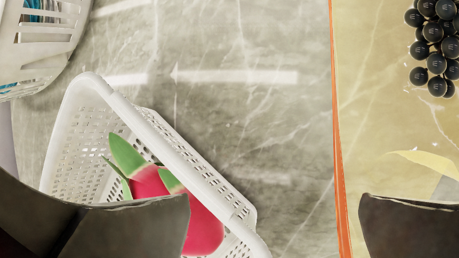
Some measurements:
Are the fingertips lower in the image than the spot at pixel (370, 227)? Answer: no
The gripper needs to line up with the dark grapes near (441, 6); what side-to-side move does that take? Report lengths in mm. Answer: 135 millimetres right
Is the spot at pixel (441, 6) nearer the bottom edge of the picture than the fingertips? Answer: no
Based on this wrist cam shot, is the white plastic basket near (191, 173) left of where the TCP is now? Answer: yes
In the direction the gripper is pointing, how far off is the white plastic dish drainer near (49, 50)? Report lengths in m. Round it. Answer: 0.22 metres
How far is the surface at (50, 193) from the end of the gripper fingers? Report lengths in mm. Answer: 331 millimetres
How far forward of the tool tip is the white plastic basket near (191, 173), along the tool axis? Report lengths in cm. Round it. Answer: 6 centimetres
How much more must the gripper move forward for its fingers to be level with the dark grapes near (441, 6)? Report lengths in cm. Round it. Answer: 12 centimetres
